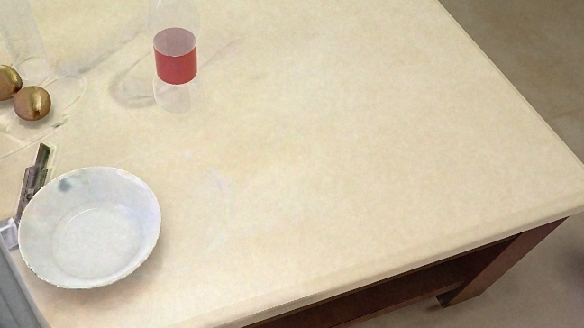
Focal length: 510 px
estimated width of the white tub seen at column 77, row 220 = 17.5 centimetres.
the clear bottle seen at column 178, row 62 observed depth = 73.3 centimetres.
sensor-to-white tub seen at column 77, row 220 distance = 69.6 centimetres.
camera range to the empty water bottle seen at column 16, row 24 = 74.9 centimetres.
